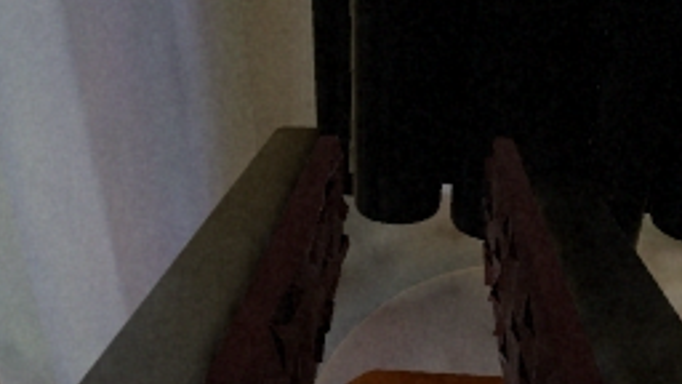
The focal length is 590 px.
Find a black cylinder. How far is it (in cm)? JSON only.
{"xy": [395, 4], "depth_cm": 7.8}
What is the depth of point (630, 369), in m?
0.033
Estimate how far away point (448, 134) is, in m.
0.095
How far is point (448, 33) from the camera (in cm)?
8.3
